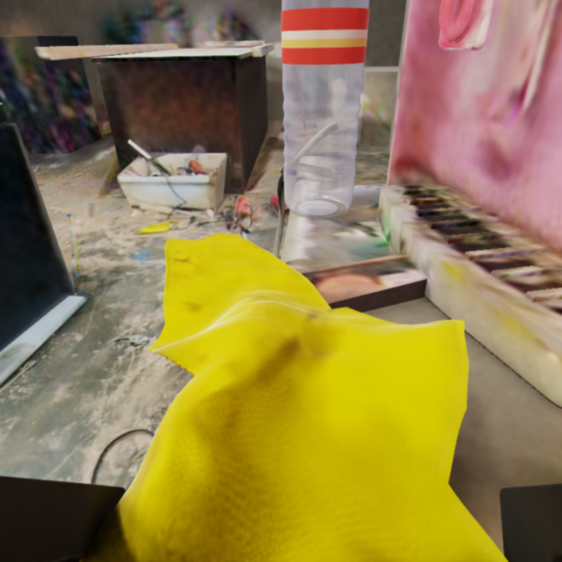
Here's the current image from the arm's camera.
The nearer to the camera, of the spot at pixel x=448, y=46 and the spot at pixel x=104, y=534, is the spot at pixel x=104, y=534.
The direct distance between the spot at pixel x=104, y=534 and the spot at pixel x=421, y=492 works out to 5.7 cm.
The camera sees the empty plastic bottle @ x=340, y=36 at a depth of 26.2 cm.
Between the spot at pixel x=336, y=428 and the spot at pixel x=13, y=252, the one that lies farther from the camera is the spot at pixel x=13, y=252.
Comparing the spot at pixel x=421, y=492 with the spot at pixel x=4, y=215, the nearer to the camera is the spot at pixel x=421, y=492.
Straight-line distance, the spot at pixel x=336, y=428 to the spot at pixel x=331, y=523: 1.8 cm.
